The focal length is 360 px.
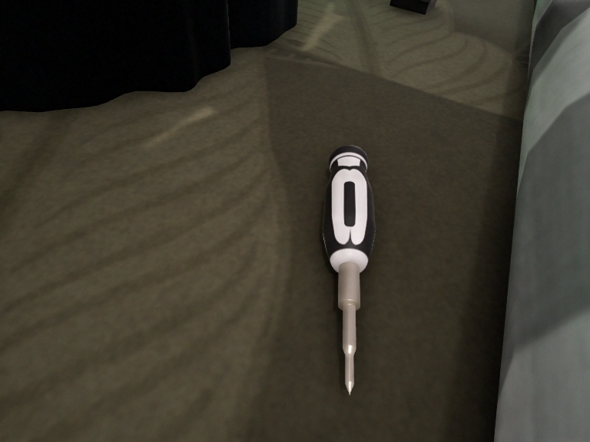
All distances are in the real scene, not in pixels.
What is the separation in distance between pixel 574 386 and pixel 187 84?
21.7 centimetres

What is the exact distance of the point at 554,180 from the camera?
11.7cm

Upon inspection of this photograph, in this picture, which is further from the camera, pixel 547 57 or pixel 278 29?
pixel 278 29

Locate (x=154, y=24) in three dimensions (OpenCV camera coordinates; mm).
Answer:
(-73, -102, 187)

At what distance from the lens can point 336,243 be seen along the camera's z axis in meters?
0.126

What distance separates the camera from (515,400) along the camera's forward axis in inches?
3.22

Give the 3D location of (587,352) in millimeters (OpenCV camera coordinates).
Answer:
(55, 25, 68)

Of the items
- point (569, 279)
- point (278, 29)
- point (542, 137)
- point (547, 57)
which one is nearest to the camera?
point (569, 279)

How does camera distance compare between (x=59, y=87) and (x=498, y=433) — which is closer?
(x=498, y=433)

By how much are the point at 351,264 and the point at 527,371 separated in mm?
56

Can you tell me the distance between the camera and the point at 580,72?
0.487 ft

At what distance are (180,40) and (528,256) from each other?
193 mm

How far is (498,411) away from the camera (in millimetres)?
100

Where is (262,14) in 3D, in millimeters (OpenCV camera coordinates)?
(-23, -145, 254)

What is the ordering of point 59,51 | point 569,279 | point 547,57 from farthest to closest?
point 547,57
point 59,51
point 569,279

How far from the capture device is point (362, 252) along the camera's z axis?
12.4 centimetres

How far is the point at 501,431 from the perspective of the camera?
0.090 metres

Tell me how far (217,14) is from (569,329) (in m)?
0.227

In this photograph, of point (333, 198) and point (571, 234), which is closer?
point (571, 234)

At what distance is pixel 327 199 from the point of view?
0.142 m

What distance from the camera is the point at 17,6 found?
0.156 m

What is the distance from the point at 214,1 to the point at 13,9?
0.099 meters

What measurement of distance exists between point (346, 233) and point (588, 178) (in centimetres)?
7.1
